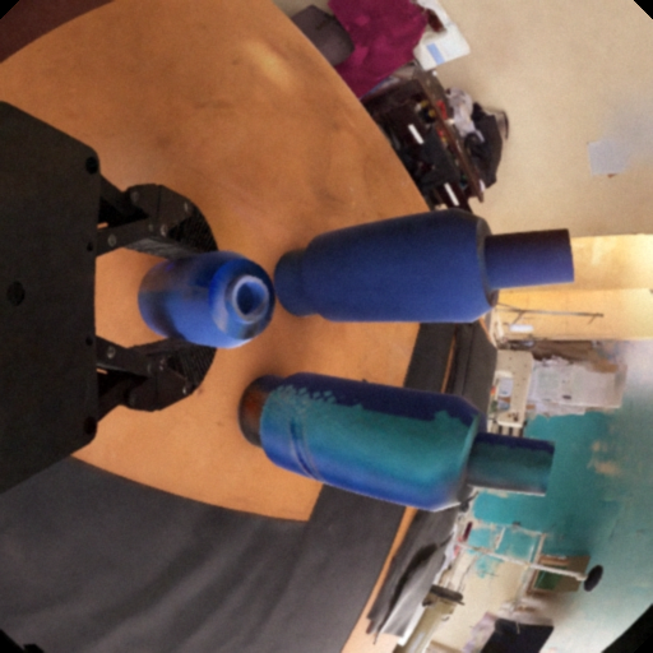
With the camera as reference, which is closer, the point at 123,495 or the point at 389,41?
the point at 123,495

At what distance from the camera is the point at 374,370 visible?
0.391 meters

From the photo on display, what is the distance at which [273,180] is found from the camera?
0.279 meters

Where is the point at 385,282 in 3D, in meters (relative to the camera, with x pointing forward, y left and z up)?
(0.176, -0.034, 0.026)

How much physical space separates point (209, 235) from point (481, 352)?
70.1cm

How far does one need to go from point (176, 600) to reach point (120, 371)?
249 millimetres

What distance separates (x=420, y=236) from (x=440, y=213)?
1.9cm

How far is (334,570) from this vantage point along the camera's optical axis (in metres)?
0.331

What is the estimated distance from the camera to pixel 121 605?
0.143 m

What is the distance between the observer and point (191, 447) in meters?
0.217

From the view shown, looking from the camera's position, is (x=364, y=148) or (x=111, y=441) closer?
(x=111, y=441)

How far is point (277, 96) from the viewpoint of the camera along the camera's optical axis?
0.915 ft

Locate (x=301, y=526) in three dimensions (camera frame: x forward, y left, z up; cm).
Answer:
(29.4, 2.8, -22.2)

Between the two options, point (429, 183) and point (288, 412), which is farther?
point (429, 183)

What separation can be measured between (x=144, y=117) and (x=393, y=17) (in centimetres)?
126.5

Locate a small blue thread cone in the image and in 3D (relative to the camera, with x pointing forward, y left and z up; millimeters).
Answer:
(180, 288), at (125, 64, 17)

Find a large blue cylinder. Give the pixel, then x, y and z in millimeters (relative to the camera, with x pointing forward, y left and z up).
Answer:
(429, 278), at (152, -53, 25)

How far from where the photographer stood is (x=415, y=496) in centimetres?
13.8

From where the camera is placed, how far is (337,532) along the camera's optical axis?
13.20 inches
